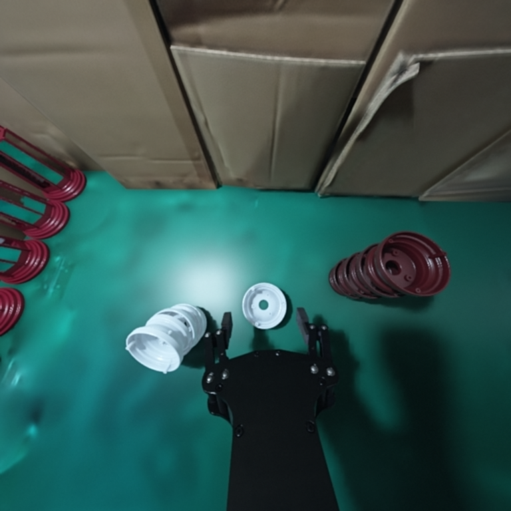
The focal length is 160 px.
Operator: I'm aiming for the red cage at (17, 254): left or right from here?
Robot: left
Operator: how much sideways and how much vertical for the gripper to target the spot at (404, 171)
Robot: right by 8.5 in / up by 6.2 in
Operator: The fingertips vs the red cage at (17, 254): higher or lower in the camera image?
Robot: lower
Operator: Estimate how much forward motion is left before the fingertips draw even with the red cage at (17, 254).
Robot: 3.8 in
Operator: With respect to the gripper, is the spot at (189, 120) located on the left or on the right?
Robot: left
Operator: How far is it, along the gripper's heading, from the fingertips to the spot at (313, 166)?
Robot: 5.1 in
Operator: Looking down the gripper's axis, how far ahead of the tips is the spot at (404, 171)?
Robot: 5.0 in
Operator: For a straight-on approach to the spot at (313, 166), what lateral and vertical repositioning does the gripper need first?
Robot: right by 3.1 in / up by 6.5 in
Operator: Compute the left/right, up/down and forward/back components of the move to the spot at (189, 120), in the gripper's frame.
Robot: left by 3.4 in / up by 8.2 in / forward by 4.0 in
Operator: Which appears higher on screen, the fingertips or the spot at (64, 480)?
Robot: the fingertips
